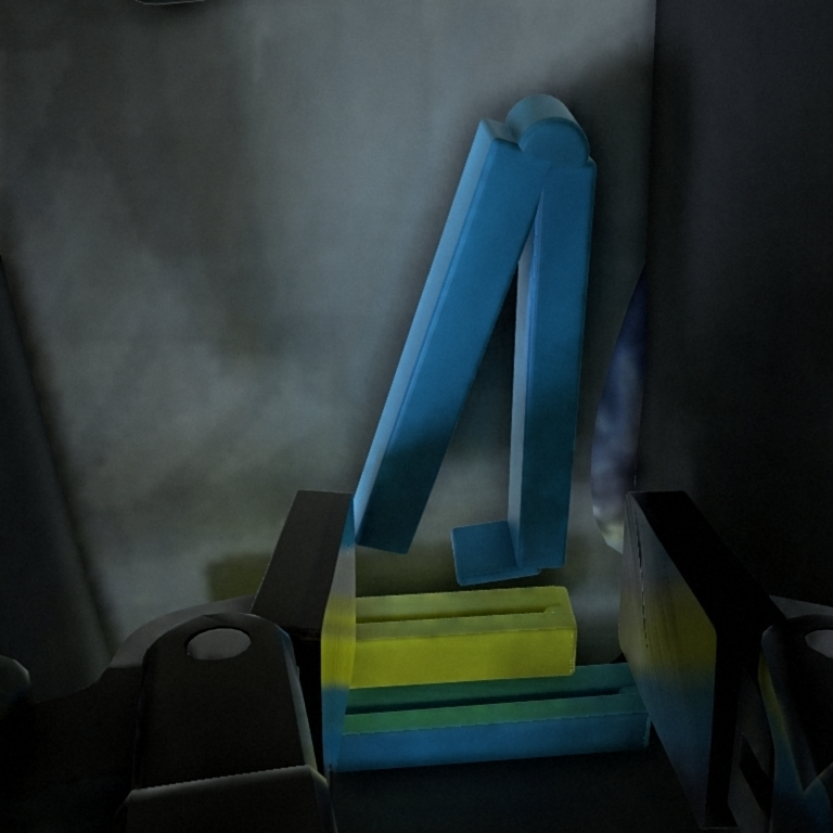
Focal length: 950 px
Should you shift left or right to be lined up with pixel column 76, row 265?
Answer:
left
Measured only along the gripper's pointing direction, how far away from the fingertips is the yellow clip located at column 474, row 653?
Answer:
roughly 0.9 cm
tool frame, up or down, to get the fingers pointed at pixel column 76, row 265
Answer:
up
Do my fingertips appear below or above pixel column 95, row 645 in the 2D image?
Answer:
above
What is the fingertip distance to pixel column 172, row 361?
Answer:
roughly 5.1 cm
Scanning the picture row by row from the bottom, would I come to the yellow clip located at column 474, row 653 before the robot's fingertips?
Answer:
yes
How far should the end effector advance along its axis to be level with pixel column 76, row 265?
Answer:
roughly 1.3 cm
